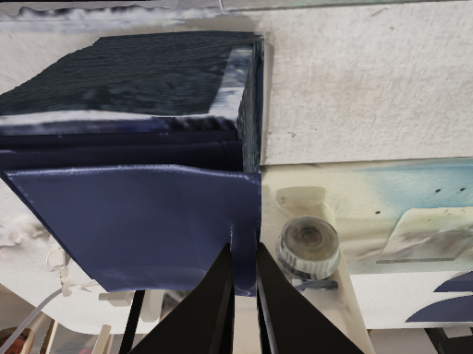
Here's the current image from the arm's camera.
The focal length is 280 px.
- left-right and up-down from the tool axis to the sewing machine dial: 4.4 cm right, 4.6 cm down
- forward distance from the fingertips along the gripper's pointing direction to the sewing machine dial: 4.4 cm
